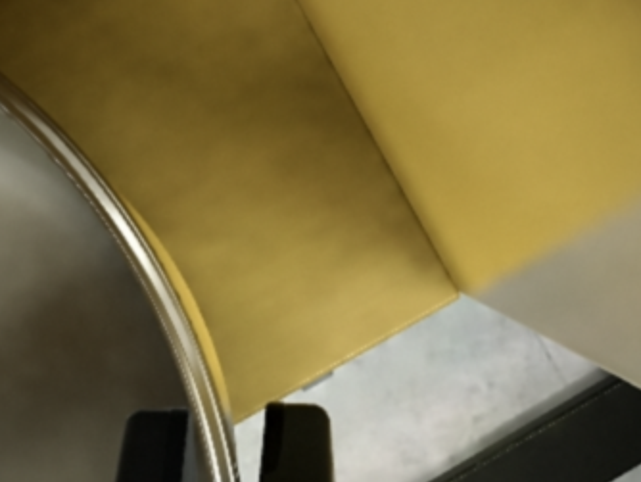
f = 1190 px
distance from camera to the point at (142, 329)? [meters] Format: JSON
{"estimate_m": 0.173}
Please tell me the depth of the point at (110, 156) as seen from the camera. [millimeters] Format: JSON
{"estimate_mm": 220}
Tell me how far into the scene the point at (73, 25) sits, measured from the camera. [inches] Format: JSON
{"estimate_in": 8.6}
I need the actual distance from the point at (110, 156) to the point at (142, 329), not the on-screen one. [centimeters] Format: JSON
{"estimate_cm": 5.7}
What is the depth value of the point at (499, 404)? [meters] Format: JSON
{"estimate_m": 0.985}
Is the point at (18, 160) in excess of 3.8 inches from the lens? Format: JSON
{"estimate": true}
